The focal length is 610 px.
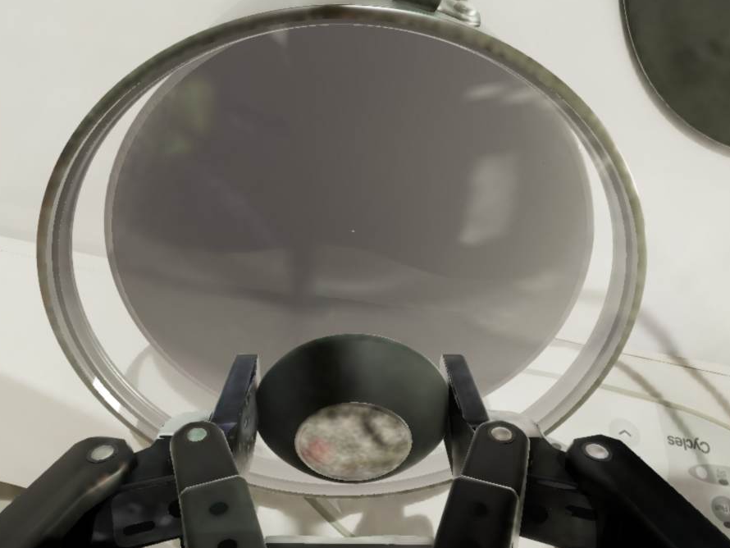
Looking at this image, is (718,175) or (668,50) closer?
(668,50)

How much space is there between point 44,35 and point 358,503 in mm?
288

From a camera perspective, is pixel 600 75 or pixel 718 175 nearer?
pixel 600 75

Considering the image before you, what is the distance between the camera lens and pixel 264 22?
145mm

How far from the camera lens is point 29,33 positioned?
0.295 m

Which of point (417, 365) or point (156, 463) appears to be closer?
point (156, 463)

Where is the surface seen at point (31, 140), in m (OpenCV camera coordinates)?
(-0.181, -0.072, 0.327)

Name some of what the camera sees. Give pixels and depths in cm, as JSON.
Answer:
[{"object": "clear glass lid", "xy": [495, 218], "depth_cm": 16.4}]

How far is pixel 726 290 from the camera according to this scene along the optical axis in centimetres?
39.5

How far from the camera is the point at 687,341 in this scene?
420mm

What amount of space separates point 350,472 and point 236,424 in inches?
1.49

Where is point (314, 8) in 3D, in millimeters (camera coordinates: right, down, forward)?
(-12, -63, 144)

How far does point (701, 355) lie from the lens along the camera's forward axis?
1.401 ft

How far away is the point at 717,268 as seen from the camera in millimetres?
385

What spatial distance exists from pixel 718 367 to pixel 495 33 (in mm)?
287

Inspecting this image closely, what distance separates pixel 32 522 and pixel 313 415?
0.211 feet

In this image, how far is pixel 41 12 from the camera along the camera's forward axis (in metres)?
0.290

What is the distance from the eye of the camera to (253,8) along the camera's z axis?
0.214 metres
